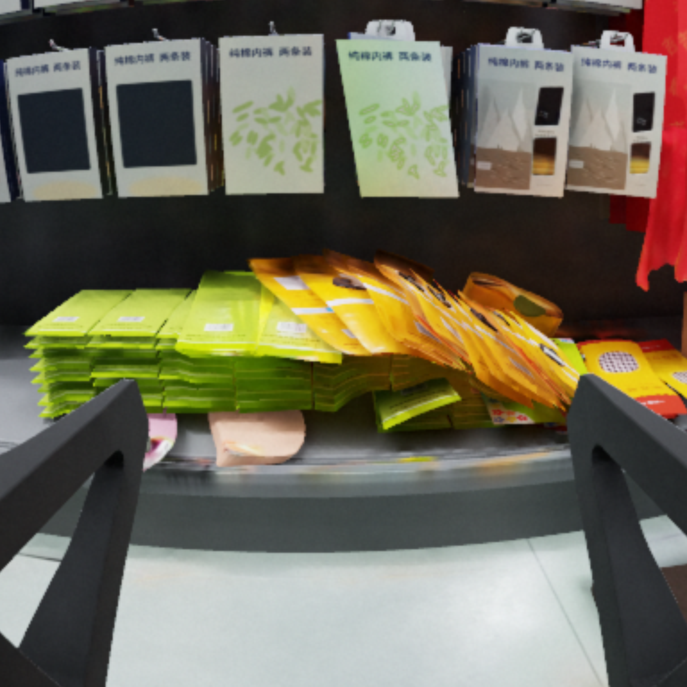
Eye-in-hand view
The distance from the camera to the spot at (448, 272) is 41.0 inches.
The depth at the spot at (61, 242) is 39.7 inches.
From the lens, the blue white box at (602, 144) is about 27.2 inches away.
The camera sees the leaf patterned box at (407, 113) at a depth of 26.0 inches.
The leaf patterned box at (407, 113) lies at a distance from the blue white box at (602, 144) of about 10.8 inches.
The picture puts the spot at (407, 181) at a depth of 27.6 inches.
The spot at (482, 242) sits 40.2 inches from the camera.
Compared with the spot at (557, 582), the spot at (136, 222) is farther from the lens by 13.8 inches.
